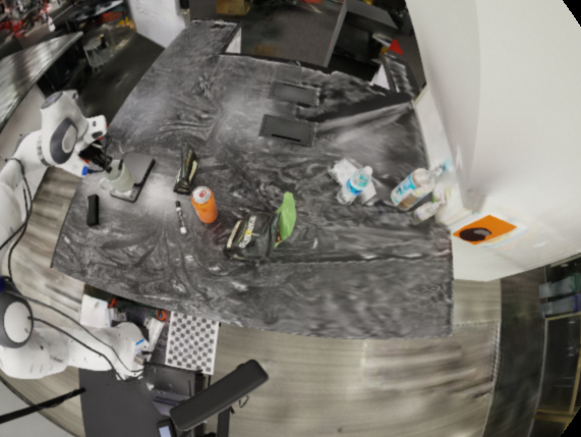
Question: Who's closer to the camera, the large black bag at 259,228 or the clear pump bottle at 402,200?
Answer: large black bag

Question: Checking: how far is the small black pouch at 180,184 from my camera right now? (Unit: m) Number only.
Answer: 0.765

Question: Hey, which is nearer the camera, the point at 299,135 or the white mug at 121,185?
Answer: white mug at 121,185

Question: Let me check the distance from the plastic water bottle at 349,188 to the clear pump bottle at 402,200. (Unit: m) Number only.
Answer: 0.256

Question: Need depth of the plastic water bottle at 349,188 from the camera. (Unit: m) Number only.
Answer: 0.816

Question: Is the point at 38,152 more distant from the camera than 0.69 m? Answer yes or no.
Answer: no

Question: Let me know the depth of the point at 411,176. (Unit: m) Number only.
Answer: 0.822

